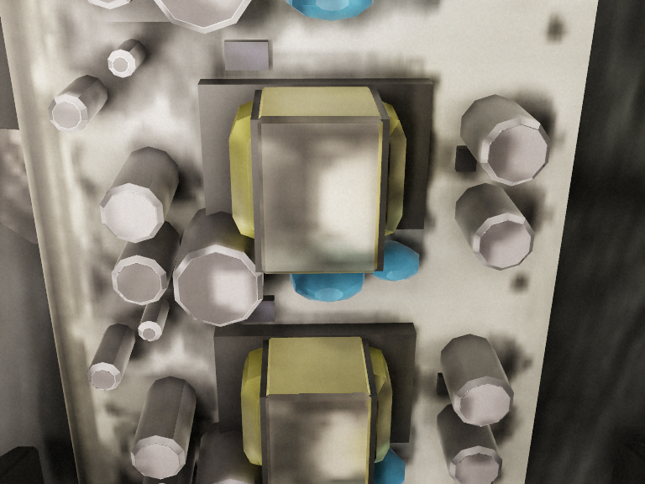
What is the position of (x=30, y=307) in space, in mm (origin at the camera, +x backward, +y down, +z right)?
(-107, 9, -41)

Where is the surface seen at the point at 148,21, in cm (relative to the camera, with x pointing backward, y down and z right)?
(-8.4, -2.5, -1.9)

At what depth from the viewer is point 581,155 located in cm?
10.0

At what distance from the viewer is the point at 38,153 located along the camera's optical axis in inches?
3.63

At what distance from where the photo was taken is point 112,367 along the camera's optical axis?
0.094m

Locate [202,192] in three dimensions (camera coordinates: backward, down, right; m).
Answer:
(-0.095, -0.006, -0.015)

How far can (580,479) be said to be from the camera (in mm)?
123

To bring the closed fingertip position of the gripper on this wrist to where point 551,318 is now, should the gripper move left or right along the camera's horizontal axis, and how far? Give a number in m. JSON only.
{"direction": "right", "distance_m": 0.032}

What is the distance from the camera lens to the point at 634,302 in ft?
0.360

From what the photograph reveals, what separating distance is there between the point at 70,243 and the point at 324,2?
0.046m

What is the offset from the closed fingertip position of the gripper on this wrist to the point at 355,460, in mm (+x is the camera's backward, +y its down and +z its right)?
(20, -8, 3)

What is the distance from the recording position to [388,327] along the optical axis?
0.338ft

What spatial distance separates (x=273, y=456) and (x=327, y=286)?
0.073ft

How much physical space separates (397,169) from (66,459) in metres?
0.073

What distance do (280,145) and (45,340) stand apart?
5.4 cm

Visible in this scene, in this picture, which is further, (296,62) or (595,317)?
(595,317)

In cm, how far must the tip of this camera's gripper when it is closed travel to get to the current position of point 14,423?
4.9

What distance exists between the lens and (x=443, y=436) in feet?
0.350

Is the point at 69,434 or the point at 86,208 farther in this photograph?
the point at 69,434

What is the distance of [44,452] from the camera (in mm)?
117

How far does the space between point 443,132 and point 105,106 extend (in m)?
0.041

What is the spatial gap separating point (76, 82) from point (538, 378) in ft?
0.242

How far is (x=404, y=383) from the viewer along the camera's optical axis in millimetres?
105

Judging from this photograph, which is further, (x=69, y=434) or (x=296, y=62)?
(x=69, y=434)
